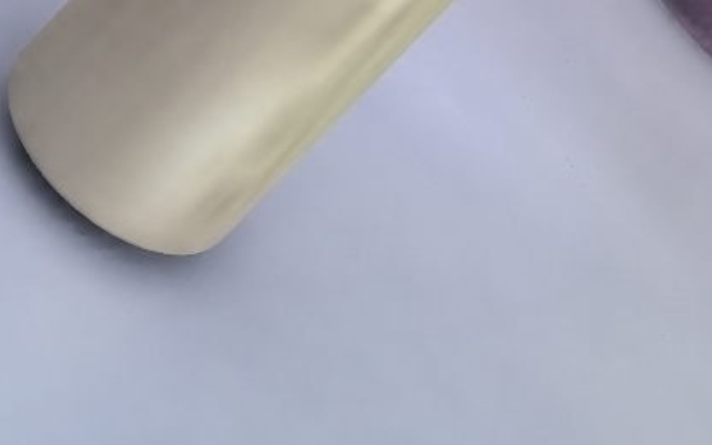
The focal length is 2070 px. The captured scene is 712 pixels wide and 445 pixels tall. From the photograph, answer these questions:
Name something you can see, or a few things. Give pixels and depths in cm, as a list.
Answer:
- cream thread cone (226,18): 39.8 cm

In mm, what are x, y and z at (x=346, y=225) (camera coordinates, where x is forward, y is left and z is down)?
(504, 2, 1)

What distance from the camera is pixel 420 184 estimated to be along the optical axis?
1.779 feet

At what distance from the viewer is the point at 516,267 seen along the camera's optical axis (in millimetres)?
550

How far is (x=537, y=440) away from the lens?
1.645 feet

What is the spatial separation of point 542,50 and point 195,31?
0.265 meters

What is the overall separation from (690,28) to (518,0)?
0.109 m

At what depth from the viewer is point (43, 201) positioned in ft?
1.411

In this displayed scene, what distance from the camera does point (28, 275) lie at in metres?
0.412

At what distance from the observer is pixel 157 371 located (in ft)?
1.377

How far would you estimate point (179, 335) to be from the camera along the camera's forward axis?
1.418ft

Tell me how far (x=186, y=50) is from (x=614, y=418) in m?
0.184

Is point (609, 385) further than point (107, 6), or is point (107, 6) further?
point (609, 385)

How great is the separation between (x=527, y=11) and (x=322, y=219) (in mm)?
187

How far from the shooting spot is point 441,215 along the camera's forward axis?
1.770 ft

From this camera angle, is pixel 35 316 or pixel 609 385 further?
pixel 609 385

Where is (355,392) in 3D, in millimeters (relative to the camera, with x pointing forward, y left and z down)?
(462, 0, 38)
